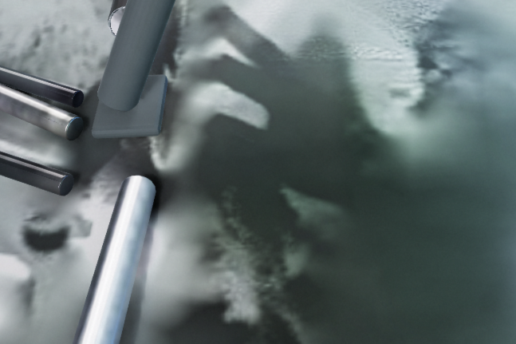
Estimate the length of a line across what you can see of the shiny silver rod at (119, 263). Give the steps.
True span ≈ 1.5 cm
Edge pixels: (98, 257), (137, 269)
Span in pixels = √((137 - 98)² + (269 - 257)²) = 41 px
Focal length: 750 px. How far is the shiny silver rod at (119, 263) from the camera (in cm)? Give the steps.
Depth = focal length × true span / span in pixels = 750 × 1.5 / 41 = 27.4 cm
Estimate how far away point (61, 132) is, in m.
0.343
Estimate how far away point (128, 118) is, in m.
0.352
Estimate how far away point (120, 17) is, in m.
0.342
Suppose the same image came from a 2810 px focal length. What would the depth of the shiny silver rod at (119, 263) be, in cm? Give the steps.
Depth = focal length × true span / span in pixels = 2810 × 1.5 / 41 = 102.8 cm
